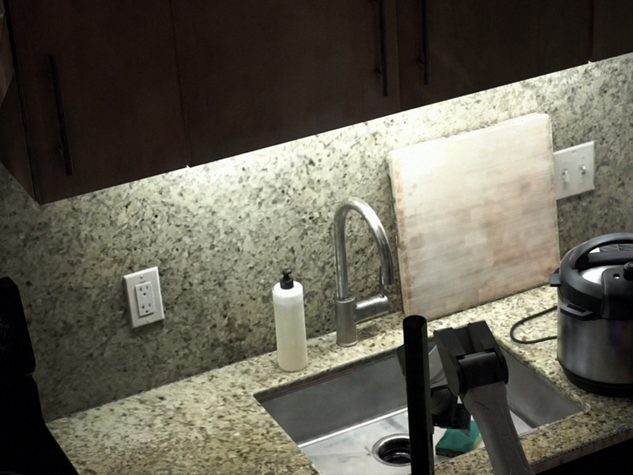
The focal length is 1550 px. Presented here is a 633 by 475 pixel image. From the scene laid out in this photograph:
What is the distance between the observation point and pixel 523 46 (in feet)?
9.15

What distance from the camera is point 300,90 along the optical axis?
2.60 meters

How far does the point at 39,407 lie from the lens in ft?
9.31

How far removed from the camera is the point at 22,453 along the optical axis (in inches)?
109.57

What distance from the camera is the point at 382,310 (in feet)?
10.37

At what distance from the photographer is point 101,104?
244.7 cm

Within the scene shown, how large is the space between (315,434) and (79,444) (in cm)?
49.7

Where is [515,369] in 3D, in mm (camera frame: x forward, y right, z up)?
(3141, 403, -267)

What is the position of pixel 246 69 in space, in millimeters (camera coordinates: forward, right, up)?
(2541, -115, 275)

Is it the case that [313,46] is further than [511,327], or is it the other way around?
[511,327]

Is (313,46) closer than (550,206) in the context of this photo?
Yes

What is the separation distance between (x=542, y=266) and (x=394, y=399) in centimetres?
44.0

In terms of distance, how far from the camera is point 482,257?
3.24 m

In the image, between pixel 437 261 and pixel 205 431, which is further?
pixel 437 261

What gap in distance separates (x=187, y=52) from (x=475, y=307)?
3.461ft

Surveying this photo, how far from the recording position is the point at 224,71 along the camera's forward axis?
252.3cm

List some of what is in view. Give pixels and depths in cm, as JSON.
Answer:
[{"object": "faucet", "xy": [355, 312], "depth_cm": 313.1}, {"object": "black power cord", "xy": [512, 330], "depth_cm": 316.1}, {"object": "wooden cutting board", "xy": [494, 225], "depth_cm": 322.9}, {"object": "white soap bottle", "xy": [294, 310], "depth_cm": 302.0}]

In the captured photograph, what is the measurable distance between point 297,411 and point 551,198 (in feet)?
2.33
